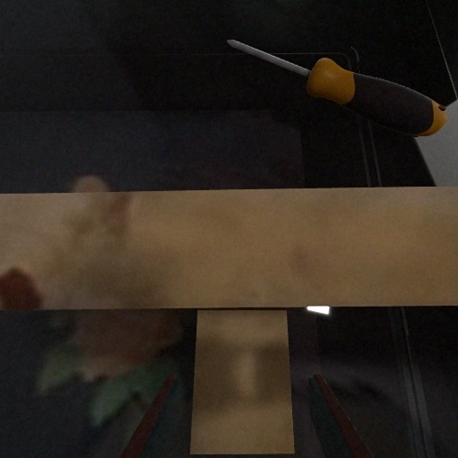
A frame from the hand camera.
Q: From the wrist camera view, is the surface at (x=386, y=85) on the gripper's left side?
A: no
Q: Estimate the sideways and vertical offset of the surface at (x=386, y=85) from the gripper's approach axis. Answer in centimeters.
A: 10.9 centimeters right, then 20.1 centimeters up
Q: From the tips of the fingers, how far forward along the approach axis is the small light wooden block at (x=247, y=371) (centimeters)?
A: 0.9 centimeters
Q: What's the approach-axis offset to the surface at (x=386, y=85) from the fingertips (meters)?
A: 0.021 meters
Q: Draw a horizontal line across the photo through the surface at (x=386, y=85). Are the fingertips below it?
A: yes
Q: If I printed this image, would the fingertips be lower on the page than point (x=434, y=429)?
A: no
